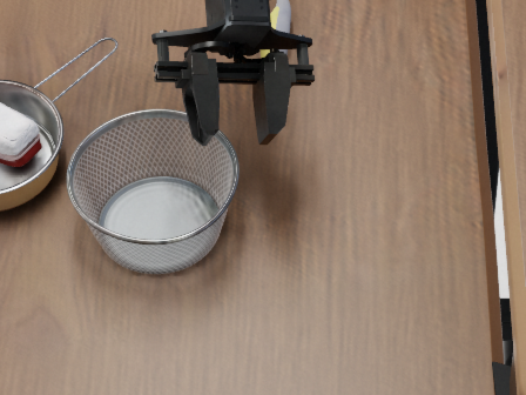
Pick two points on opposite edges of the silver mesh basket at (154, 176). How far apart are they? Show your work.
Real size ≈ 11.0 cm
Opposite edges: (119, 264), (177, 110)
Size in the image = √((177 - 119)² + (264 - 110)²) = 165 px
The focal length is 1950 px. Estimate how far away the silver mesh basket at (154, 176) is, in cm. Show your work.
Distance from the camera = focal length · real size / size in the image = 1950 · 11.0 / 165 = 130.0 cm
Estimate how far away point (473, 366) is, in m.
1.203
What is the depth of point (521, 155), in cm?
113.2
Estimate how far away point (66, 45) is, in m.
1.400
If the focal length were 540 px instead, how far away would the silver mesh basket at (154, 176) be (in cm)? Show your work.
Distance from the camera = focal length · real size / size in the image = 540 · 11.0 / 165 = 36.0 cm
